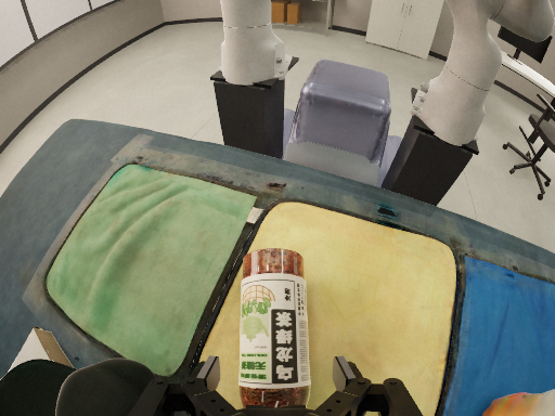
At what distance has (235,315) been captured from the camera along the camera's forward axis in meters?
0.262

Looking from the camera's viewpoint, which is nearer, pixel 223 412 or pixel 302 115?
pixel 223 412

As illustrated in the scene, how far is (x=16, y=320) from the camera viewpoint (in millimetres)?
221

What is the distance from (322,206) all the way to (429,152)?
335 millimetres

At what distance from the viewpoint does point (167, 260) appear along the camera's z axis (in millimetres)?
297

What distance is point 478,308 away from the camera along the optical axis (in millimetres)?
251

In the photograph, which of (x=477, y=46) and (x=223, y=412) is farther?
(x=477, y=46)

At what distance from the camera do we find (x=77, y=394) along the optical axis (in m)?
0.127

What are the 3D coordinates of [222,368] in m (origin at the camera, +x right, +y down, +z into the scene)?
(-0.058, 0.171, 0.227)

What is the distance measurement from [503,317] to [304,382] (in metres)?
0.309

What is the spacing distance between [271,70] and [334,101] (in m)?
0.172

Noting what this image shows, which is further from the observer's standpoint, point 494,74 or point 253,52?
point 253,52

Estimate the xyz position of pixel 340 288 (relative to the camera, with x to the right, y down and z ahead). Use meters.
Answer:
(0.074, 0.094, 0.280)

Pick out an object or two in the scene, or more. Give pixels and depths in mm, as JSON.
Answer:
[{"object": "green cloth", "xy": [157, 230], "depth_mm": 322}, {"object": "brown bottle", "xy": [268, 309], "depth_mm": 206}]

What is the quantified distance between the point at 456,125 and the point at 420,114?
9.1 centimetres

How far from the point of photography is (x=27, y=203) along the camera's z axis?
0.353 meters

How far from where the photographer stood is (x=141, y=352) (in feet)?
0.756

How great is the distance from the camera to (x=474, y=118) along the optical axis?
15.53 inches
